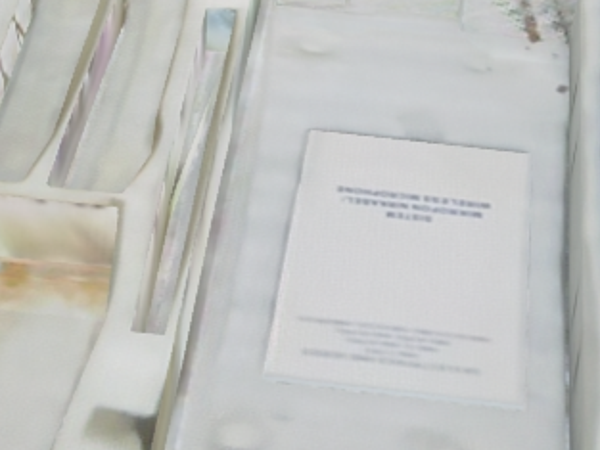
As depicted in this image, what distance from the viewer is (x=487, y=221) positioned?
3.635 ft

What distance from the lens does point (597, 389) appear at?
0.937m

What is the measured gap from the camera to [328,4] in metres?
1.279

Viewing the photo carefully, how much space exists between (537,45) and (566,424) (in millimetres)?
380

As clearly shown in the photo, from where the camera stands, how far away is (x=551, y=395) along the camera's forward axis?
1002 mm

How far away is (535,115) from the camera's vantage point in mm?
1198

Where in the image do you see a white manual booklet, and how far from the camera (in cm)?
[393, 292], 105.4 cm

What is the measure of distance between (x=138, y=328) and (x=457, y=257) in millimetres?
226

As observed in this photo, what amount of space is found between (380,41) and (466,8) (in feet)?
0.233

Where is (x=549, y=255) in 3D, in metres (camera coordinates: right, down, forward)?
(0.166, 0.020, 1.091)

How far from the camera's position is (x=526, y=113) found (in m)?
1.199

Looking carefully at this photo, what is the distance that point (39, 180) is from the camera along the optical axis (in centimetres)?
103.8

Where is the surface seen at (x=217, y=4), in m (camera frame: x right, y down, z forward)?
(-0.061, -0.163, 1.190)

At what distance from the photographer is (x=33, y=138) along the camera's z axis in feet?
3.706
